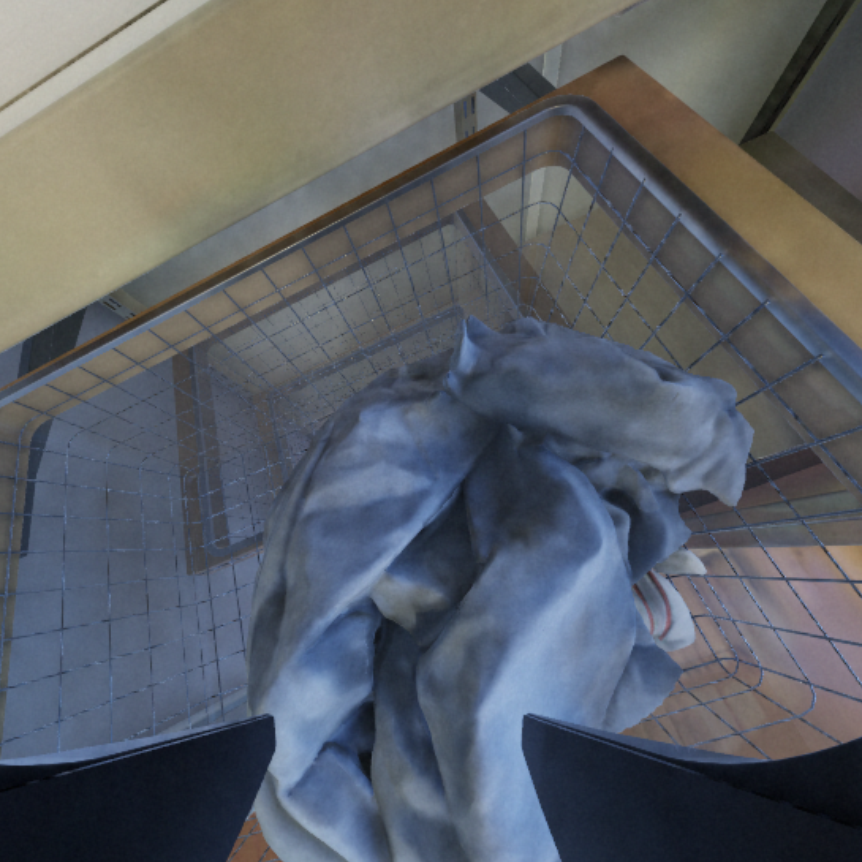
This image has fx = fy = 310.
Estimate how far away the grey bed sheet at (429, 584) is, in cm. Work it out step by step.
Actual size ~ 24.3 cm
Edges: (272, 503), (660, 704)
Size in pixels = sqrt((660 - 272)**2 + (704 - 503)**2) = 437 px
Depth = focal length * actual size / size in pixels = 310 * 24.3 / 437 = 17.2 cm
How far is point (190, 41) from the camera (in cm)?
6.5
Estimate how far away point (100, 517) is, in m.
0.311
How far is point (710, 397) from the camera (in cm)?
13.8
